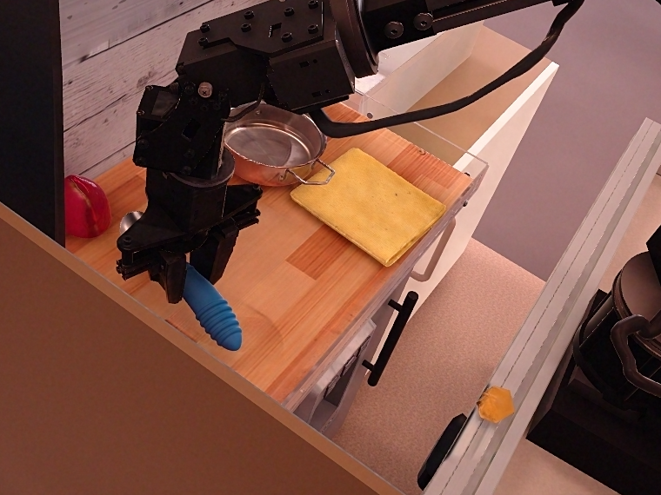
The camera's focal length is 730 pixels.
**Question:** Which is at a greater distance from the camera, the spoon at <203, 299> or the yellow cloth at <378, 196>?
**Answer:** The yellow cloth

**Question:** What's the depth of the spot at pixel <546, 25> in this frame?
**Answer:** 213.0 cm

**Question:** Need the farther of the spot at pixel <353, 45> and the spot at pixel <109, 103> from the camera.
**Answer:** The spot at pixel <109, 103>

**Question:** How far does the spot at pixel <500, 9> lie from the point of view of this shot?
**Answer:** 33.1 cm

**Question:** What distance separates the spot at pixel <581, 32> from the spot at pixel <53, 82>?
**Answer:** 200.7 cm

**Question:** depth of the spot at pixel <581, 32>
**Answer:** 214.8 cm

